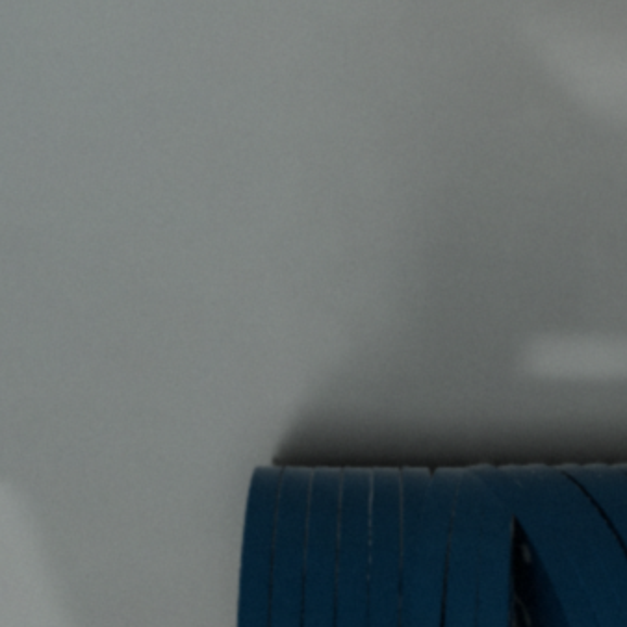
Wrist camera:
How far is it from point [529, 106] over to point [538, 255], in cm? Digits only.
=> 1.7
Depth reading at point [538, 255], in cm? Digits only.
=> 12.1
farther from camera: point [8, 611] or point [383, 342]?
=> point [8, 611]
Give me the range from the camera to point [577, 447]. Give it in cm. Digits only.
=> 13.9
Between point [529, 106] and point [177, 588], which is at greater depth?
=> point [177, 588]
